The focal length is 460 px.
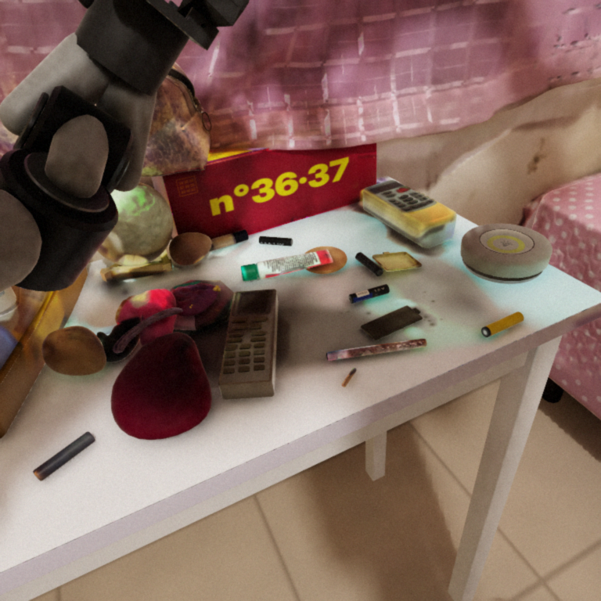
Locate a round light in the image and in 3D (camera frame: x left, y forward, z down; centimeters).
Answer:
(511, 248), at (-22.4, 48.9, -5.5)

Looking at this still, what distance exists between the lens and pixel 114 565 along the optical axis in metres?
1.014

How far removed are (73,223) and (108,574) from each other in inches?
40.69

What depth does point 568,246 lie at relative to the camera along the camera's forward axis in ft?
3.001

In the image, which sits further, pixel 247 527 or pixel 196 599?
pixel 247 527

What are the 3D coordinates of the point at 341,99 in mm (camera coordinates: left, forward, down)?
(-53, 598, -260)

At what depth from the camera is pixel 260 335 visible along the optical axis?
42.6cm

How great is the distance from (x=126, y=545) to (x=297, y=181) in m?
0.453

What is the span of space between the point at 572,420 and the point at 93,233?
4.332ft

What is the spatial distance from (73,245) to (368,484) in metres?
1.032

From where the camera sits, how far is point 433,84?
0.621m

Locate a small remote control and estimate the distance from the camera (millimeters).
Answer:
(254,378), 383 millimeters

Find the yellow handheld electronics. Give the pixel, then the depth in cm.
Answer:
[383,200], 60.5 cm

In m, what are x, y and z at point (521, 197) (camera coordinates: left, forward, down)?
(-0.475, 0.990, -0.221)

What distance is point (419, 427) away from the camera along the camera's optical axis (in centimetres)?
123.8

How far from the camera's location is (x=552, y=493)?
3.487 feet

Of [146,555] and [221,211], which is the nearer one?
[221,211]

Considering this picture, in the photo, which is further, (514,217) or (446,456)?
(446,456)

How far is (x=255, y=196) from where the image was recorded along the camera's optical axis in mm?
599

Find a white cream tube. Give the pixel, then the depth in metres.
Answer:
(302, 264), 0.526 metres

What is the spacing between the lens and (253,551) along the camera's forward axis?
3.326ft

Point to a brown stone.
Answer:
(69, 352)

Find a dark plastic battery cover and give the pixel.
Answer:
[372,329]
